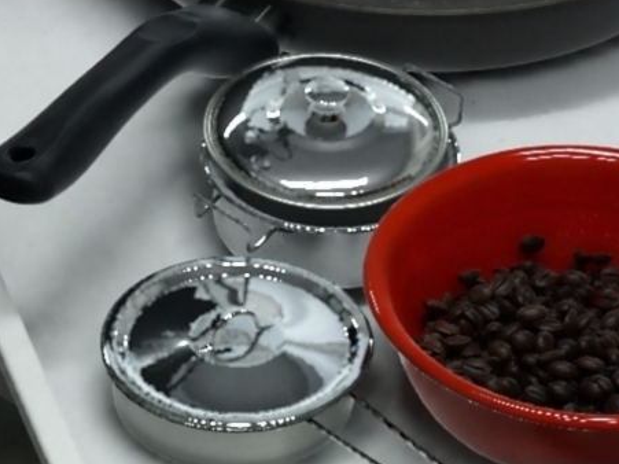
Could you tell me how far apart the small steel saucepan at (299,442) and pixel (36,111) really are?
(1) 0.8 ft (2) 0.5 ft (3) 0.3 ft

(1) 0.8 ft

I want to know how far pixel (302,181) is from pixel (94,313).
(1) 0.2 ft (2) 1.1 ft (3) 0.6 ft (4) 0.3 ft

(4) 0.3 ft

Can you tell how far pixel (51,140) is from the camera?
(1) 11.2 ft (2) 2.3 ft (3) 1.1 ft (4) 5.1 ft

(4) 5.1 ft

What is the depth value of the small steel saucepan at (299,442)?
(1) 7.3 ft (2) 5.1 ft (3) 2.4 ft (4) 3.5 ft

(2) 5.1 ft

